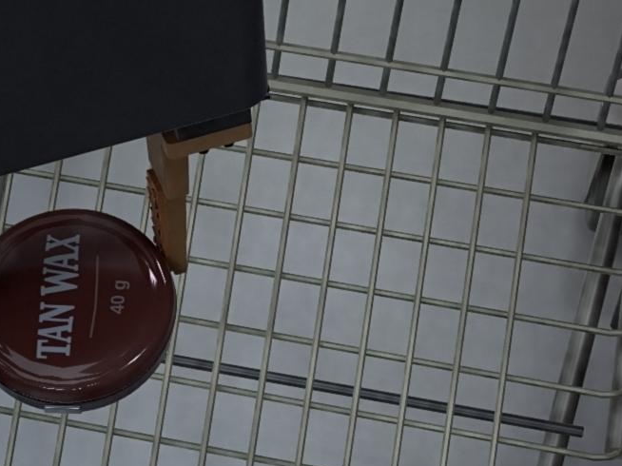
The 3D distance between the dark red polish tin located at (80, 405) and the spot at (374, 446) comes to three feet.
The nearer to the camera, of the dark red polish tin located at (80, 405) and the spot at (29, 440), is the dark red polish tin located at (80, 405).
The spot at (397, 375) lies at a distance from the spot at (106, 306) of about three feet.
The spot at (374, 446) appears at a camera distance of seven feet.
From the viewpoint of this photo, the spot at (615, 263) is seven feet away.
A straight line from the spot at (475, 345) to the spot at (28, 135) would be four feet long.
